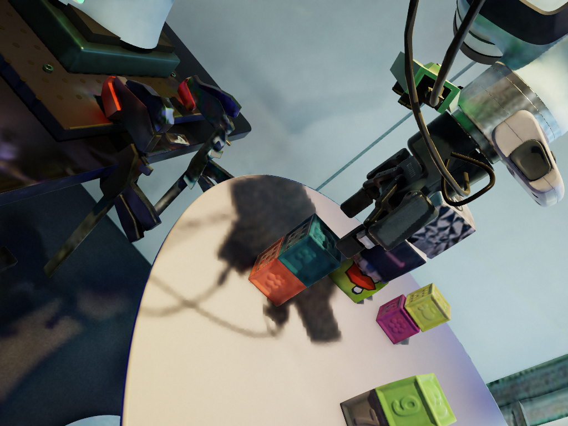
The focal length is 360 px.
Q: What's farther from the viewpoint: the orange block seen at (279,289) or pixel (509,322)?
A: Pixel (509,322).
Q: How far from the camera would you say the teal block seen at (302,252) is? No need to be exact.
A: 16 in.
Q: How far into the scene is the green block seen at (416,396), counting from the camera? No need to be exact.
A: 15 in.
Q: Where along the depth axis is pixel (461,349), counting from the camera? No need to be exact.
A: 36 in.
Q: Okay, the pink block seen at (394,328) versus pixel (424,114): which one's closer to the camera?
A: The pink block seen at (394,328).
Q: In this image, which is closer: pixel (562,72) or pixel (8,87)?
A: Pixel (562,72).
